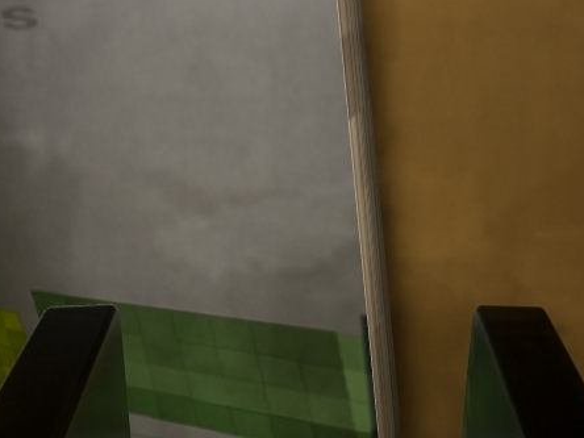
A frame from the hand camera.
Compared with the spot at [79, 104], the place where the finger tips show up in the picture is lower.
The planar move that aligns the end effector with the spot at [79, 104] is 0.036 meters left and 0.013 meters up.
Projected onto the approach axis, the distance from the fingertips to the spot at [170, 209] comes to 0.049 meters.
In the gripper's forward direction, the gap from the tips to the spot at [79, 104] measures 0.055 meters.
